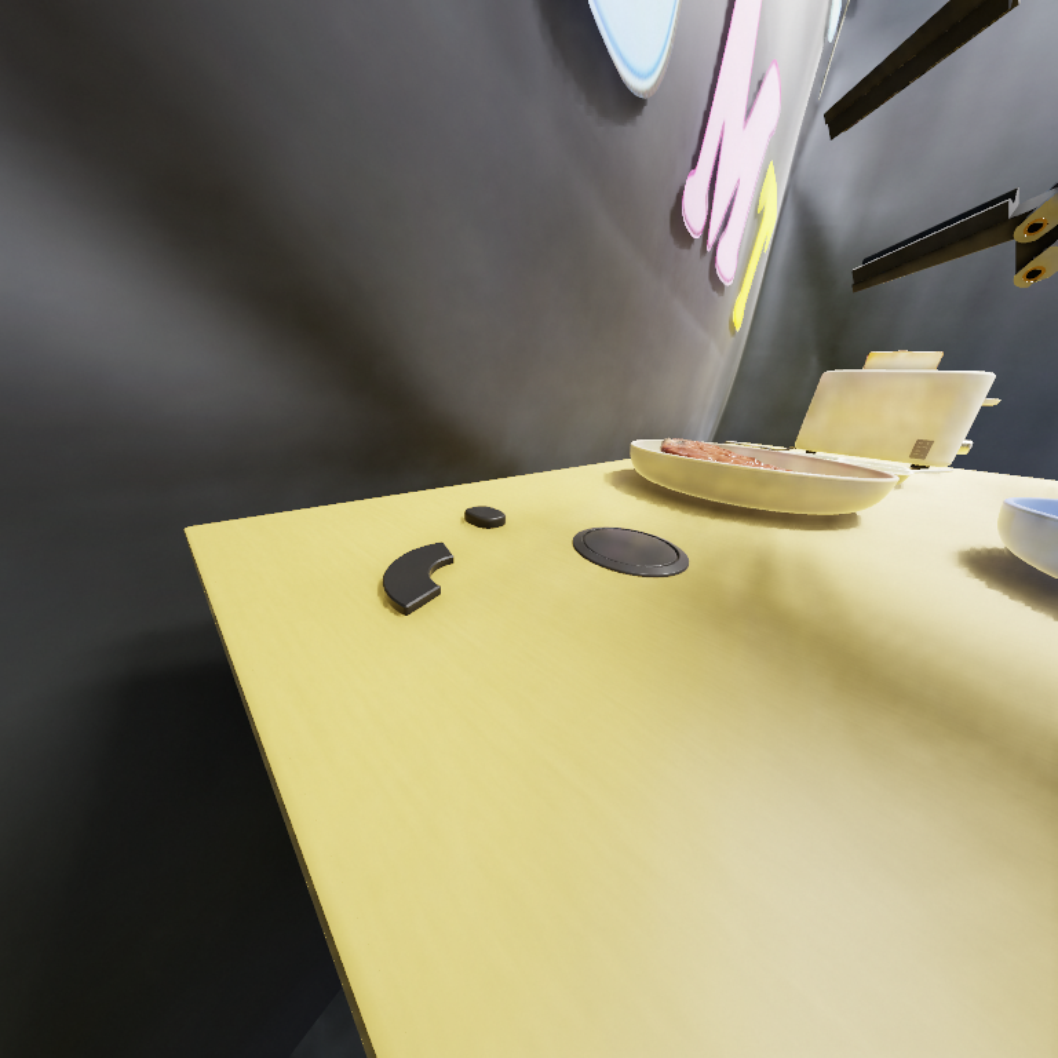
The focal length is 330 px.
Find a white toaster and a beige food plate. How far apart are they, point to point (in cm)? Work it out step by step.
White toaster: at (944, 413), depth ≈ 57.0 cm
Beige food plate: at (776, 486), depth ≈ 22.6 cm
Gap in the image plane ≈ 57.4 cm
Depth gap = 57.0 - 22.6 = 34.4 cm
Total distance = sqrt(gap in the image plane^2 + depth gap^2) = sqrt(57.4^2 + 34.4^2) = 66.9 cm
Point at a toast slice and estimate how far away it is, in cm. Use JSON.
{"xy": [880, 358], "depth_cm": 62.4}
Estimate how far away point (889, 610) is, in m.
0.133
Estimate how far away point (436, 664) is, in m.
0.088
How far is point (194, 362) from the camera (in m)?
0.157
